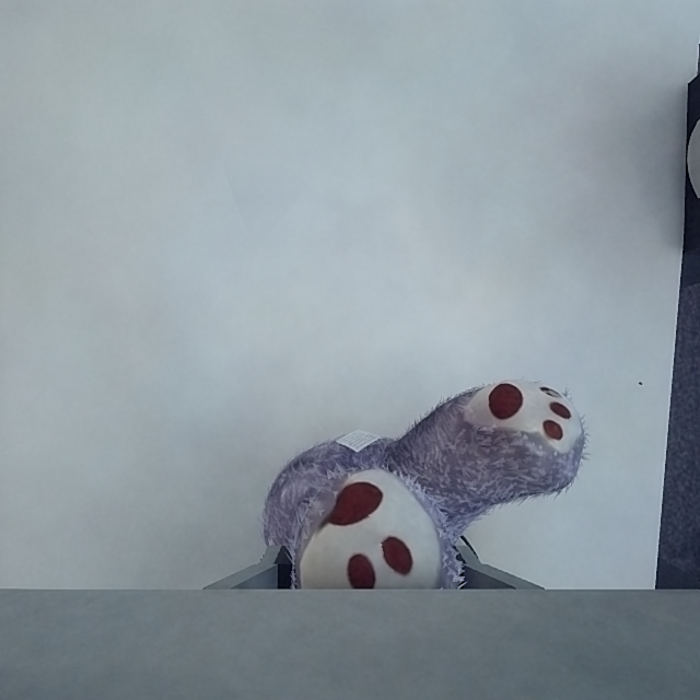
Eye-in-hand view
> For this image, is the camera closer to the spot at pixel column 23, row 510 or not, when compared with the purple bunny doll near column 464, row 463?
nope
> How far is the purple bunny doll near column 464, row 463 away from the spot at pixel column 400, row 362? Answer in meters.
0.184
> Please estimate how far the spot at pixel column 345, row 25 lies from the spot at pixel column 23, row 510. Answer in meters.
0.547
